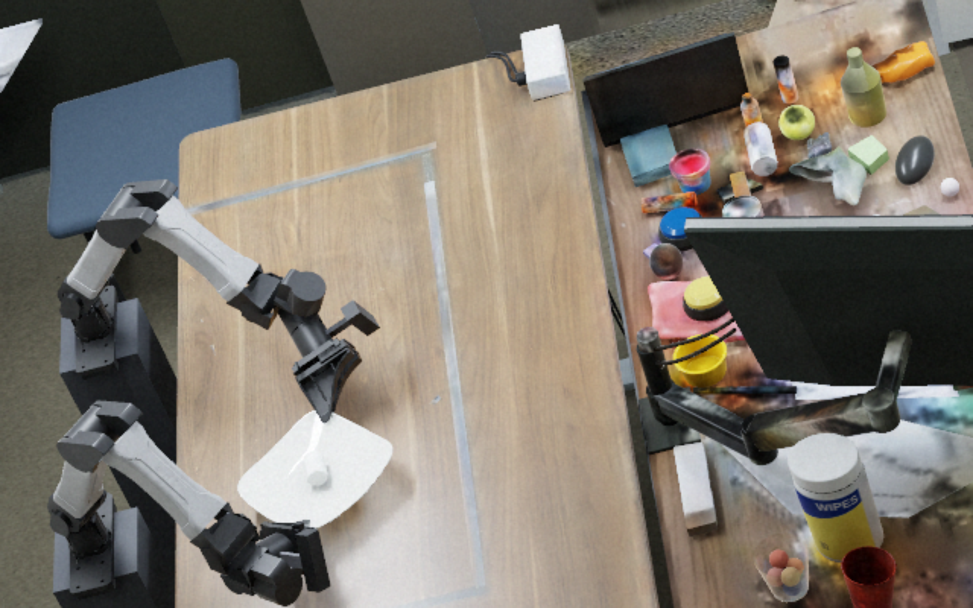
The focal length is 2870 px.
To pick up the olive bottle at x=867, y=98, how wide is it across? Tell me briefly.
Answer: 0.07 m, roughly.
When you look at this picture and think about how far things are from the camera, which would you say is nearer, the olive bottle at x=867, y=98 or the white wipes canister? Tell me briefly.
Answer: The white wipes canister, I think.
